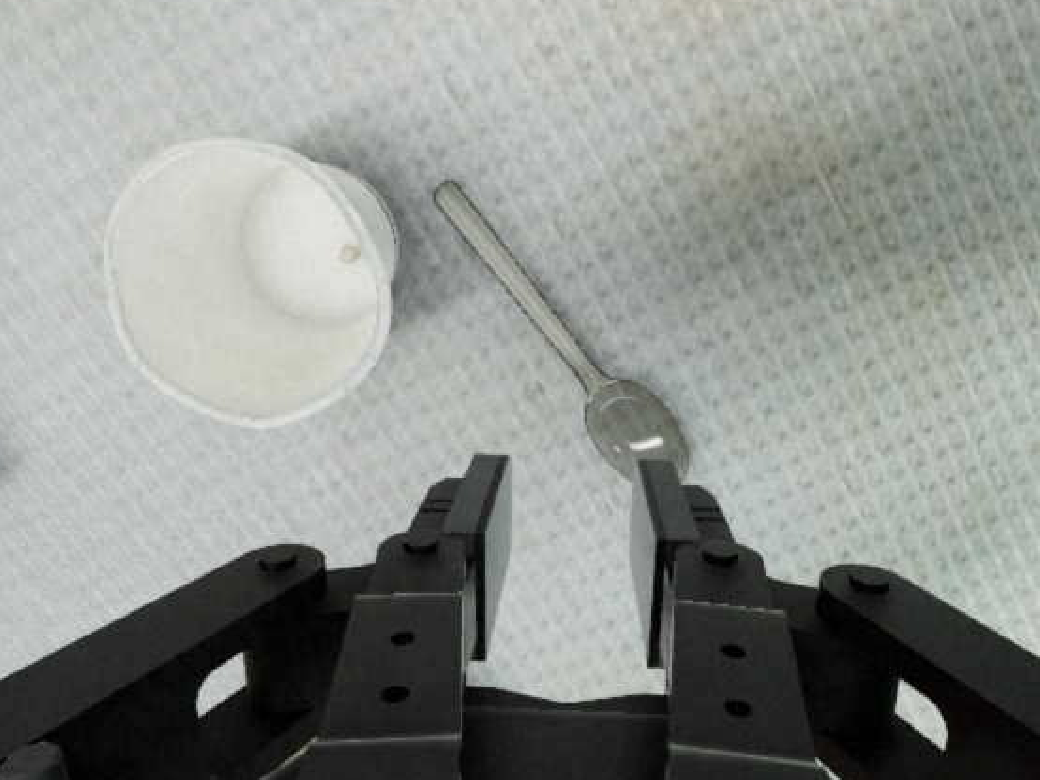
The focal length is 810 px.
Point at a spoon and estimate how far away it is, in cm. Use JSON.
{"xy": [612, 420], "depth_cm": 29.6}
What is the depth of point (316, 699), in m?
0.109
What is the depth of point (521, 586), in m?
0.321
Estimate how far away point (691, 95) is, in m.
0.264
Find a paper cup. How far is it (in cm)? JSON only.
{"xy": [259, 255], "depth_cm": 28.1}
